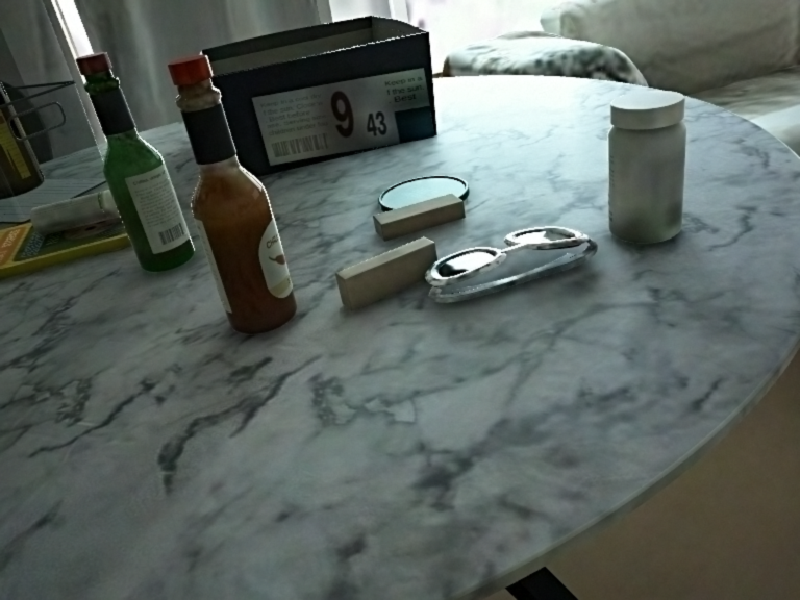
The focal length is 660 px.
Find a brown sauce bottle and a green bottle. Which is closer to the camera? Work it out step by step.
Brown sauce bottle: pixel (240, 223), depth ≈ 40.9 cm
Green bottle: pixel (164, 234), depth ≈ 55.4 cm
Depths: 40.9 < 55.4
Answer: brown sauce bottle
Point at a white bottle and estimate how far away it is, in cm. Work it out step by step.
Pixel: (634, 215)
Edge pixels: (647, 129), (647, 243)
Apparent size = 243 − 129 = 114 px
Real size ≈ 8.0 cm
Depth = focal length × real size ÷ apparent size = 660 × 8.0 ÷ 114 = 46.3 cm
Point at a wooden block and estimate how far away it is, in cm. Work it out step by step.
Pixel: (388, 275)
Edge pixels: (339, 293), (436, 253)
Apparent size = √((436 − 339)² + (293 − 253)²) = 105 px
Real size ≈ 7.5 cm
Depth = focal length × real size ÷ apparent size = 660 × 7.5 ÷ 105 = 47.1 cm
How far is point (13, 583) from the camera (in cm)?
29.4
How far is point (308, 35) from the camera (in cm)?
98.8
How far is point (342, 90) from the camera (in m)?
0.738
